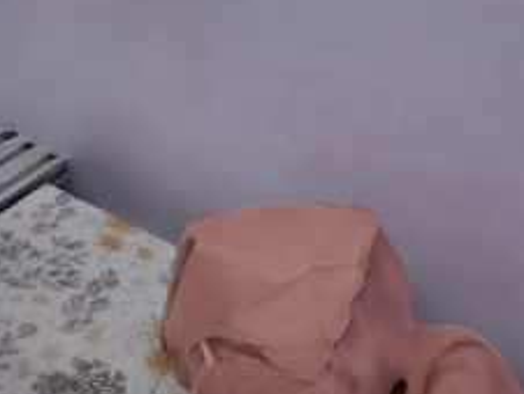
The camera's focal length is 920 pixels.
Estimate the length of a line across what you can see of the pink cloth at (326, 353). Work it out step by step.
Physical size ≈ 26.2 cm
Edges: (165, 353), (498, 353)
Apparent size = 498 − 165 = 333 px
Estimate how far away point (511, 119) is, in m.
0.905
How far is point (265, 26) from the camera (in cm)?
93.9
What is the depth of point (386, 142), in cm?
95.1
